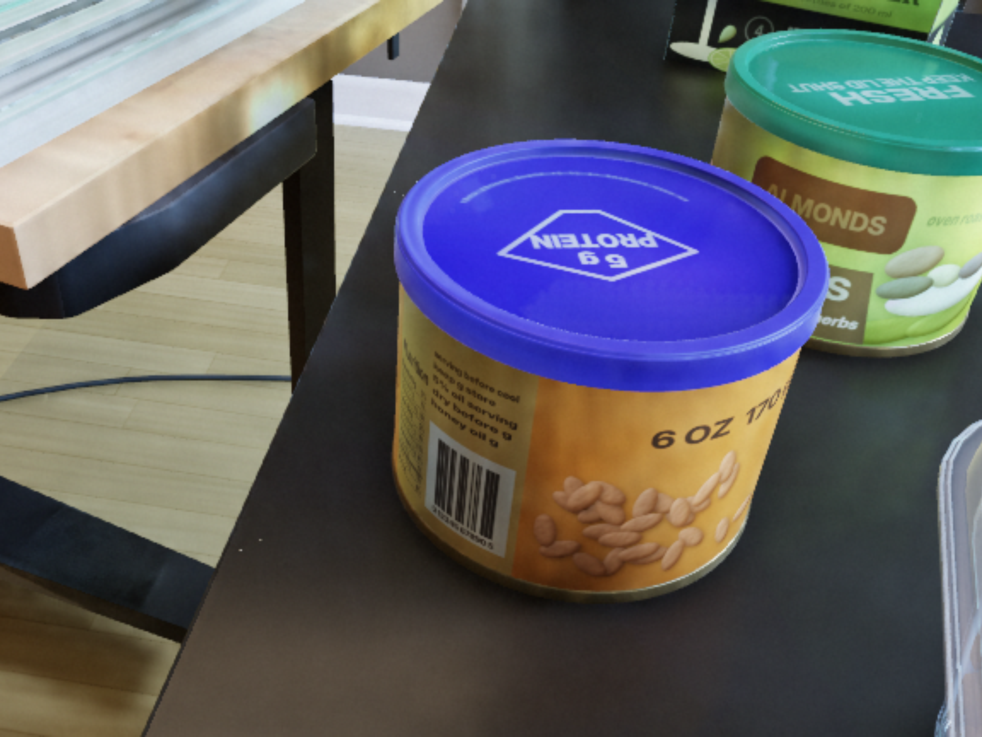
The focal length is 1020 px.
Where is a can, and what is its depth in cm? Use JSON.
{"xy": [542, 476], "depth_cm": 19.2}
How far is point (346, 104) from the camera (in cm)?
215.3
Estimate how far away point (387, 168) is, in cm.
201.3
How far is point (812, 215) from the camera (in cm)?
27.0
